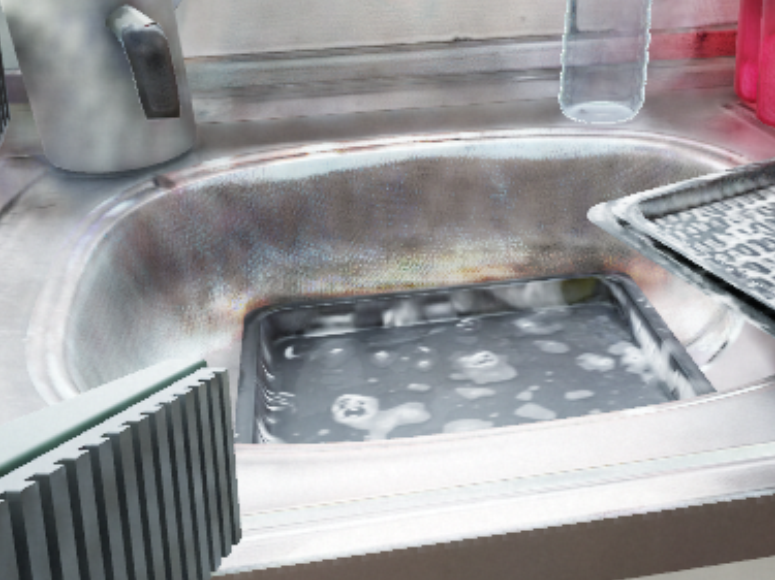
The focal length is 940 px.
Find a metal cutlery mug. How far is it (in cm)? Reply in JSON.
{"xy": [120, 62], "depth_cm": 57.7}
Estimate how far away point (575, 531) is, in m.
0.339
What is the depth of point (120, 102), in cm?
58.9
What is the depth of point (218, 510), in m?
0.110
